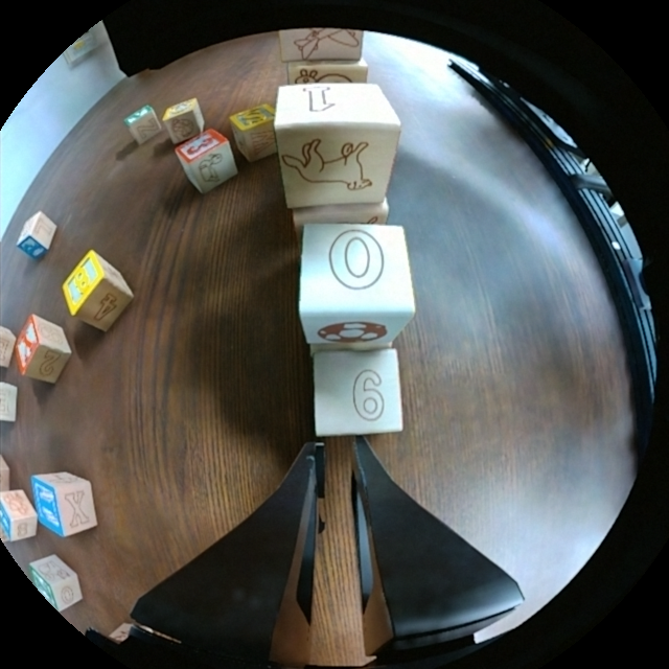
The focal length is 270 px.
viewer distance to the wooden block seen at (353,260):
0.071 m
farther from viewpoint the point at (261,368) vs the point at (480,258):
the point at (480,258)
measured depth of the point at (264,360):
0.123 m
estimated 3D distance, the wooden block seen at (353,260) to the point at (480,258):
0.114 m
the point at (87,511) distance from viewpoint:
0.085 m
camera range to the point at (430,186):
0.160 m
